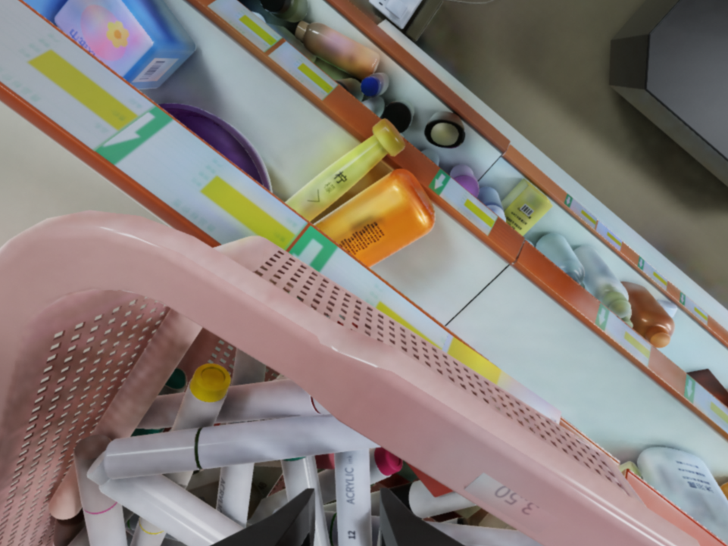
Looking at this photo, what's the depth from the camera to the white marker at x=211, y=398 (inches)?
Around 6.2in.
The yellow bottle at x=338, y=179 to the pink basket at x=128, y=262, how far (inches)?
Around 16.5in.
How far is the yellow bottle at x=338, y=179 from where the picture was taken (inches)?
Around 19.8in.
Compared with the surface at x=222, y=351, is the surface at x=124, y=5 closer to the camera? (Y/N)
N.
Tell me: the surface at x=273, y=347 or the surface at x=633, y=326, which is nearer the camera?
The surface at x=273, y=347.
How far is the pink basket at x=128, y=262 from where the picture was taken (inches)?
Around 3.8in.
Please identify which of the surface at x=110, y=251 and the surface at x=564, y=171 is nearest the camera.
The surface at x=110, y=251.
